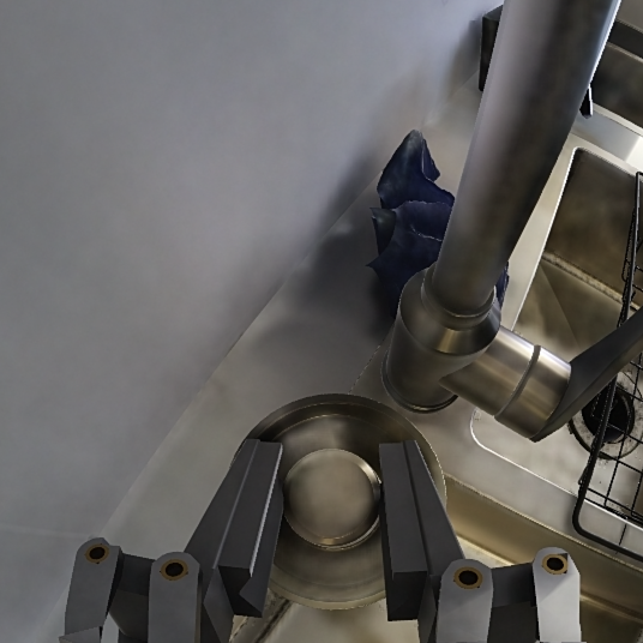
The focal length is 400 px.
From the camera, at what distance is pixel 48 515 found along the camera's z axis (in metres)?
0.145

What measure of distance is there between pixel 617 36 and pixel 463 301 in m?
1.218

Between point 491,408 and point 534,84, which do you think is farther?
point 491,408

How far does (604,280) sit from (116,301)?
53.2 centimetres

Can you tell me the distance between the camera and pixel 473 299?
0.439 feet

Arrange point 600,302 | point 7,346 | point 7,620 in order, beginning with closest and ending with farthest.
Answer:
point 7,346
point 7,620
point 600,302

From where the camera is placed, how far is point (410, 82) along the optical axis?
273mm

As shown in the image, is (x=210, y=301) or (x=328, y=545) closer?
(x=328, y=545)

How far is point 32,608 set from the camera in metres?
0.146

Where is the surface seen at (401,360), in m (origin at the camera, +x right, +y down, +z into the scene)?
(0.036, 0.018, 0.181)

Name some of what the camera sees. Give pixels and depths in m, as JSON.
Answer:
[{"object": "black wire sink rack", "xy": [601, 427], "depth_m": 0.194}, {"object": "steel tap valve", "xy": [539, 396], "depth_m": 0.149}, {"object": "steel tap pipe", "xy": [540, 64], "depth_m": 0.060}, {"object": "steel sink", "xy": [469, 467], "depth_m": 0.197}]

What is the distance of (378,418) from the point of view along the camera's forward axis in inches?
5.85

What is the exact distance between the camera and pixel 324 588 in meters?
0.120

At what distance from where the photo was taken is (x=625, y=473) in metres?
0.329

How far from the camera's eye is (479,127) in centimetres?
8.5

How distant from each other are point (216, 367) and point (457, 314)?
5.95 inches

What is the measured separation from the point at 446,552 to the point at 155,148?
0.149m

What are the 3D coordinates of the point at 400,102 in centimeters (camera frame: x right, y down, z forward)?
(5.8, -17.0, 27.6)
